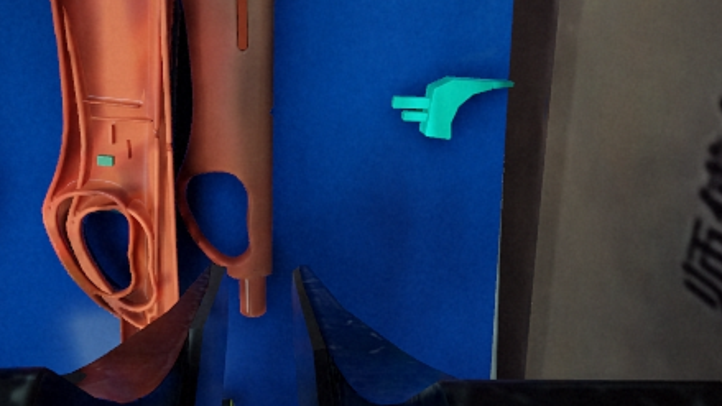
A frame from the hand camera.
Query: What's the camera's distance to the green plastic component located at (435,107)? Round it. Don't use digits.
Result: Twenty centimetres.
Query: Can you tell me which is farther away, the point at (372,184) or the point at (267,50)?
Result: The point at (372,184).
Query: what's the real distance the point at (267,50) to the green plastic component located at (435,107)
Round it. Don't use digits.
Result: Six centimetres.
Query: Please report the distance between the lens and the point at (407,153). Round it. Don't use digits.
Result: Twenty-one centimetres.
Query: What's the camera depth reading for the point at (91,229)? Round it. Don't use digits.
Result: Twenty centimetres.
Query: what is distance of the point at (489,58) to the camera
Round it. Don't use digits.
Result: Twenty-one centimetres.
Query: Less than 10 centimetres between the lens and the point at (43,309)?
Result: No.
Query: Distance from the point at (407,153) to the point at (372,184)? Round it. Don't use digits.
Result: Two centimetres.
